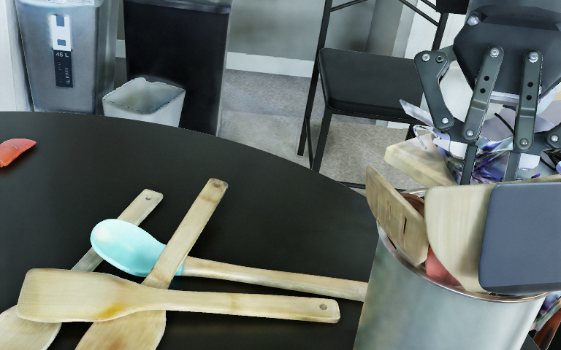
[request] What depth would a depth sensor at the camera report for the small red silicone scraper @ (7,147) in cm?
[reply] It's about 78.7 centimeters away.
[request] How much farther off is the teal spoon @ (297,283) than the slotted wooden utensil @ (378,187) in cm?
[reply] Looks like 25.3 centimeters.
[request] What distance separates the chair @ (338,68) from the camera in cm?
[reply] 204.8 centimeters, roughly.
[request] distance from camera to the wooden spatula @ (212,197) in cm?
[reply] It's about 71.3 centimeters away.
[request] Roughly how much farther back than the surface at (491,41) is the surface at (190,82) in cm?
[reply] Looks like 176.1 centimeters.
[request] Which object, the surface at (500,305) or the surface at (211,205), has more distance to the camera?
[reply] I think the surface at (211,205).
